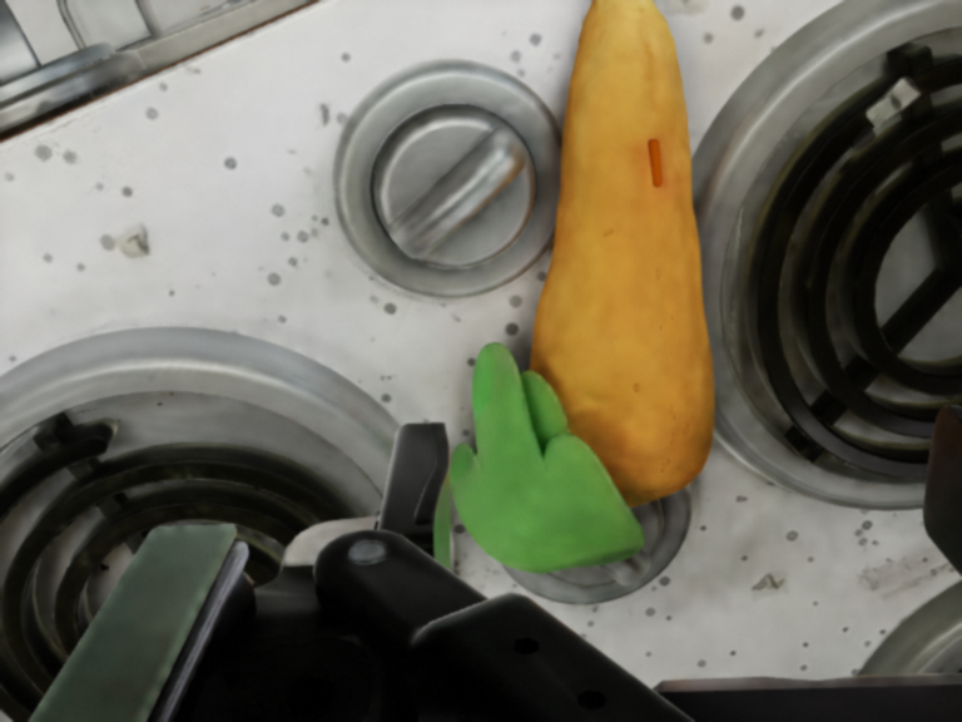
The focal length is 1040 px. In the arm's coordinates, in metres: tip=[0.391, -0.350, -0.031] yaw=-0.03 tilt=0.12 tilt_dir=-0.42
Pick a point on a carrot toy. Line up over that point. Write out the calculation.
Carrot toy: at (540, 454)
Spot straight below the gripper: (612, 333)
Offset right in the picture ≈ -0.015 m
Offset up in the picture ≈ -0.026 m
Picture right, in the arm's axes = (cos(yaw), sin(yaw)) = (cos(-0.03), sin(-0.03)) = (1.000, -0.030)
Picture up, in the arm's axes = (-sin(yaw), cos(yaw)) = (0.030, 1.000)
Move = offset right · picture right + offset up · picture up = -0.015 · (1.000, -0.030) + (-0.026) · (0.030, 1.000) = (-0.016, -0.026) m
New position = tip + move = (0.391, -0.350) + (-0.016, -0.026) = (0.375, -0.376) m
Length of the move = √((-0.016)² + (-0.026)²) = 0.031 m
Lined up before the move (within 0.02 m)? 0.031 ≥ 0.02, so no
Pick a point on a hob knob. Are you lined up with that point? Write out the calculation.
Hob knob: at (477, 199)
Spot straight below the gripper: (612, 333)
Offset right in the picture ≈ -0.026 m
Offset up in the picture ≈ 0.026 m
Picture right, in the arm's axes = (cos(yaw), sin(yaw)) = (cos(-0.03), sin(-0.03)) = (1.000, -0.030)
Picture up, in the arm's axes = (-sin(yaw), cos(yaw)) = (0.030, 1.000)
Move = offset right · picture right + offset up · picture up = -0.026 · (1.000, -0.030) + 0.026 · (0.030, 1.000) = (-0.025, 0.027) m
New position = tip + move = (0.391, -0.350) + (-0.025, 0.027) = (0.366, -0.323) m
Length of the move = √((-0.025)² + 0.027²) = 0.037 m
Lined up (within 0.02 m)? 0.037 ≥ 0.02, so no
